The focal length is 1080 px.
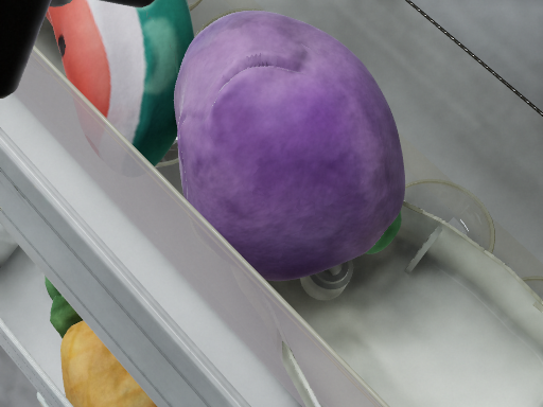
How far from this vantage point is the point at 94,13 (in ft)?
1.14

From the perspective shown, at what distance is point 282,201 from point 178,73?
7.1 centimetres

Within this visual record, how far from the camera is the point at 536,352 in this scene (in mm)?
343

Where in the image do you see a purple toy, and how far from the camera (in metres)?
(329, 129), 0.296 metres

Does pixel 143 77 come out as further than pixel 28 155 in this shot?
No

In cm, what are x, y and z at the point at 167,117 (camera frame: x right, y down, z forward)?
(-3.5, -2.9, 36.0)

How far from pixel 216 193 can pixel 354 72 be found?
0.05 metres

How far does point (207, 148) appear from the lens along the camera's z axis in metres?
0.30

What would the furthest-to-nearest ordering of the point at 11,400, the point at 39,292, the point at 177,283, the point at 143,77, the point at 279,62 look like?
the point at 11,400, the point at 39,292, the point at 177,283, the point at 143,77, the point at 279,62

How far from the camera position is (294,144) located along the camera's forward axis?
295mm

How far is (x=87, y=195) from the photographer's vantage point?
0.40 metres

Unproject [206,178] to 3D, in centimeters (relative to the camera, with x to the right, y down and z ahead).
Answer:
(-1.8, -0.7, 30.7)

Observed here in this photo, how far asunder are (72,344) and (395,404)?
1.137 feet

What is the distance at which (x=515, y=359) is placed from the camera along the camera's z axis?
1.124 ft

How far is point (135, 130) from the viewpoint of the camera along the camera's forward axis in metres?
0.36

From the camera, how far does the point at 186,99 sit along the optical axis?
1.073 ft

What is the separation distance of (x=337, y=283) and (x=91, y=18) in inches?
4.54

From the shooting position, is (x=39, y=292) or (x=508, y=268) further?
(x=39, y=292)
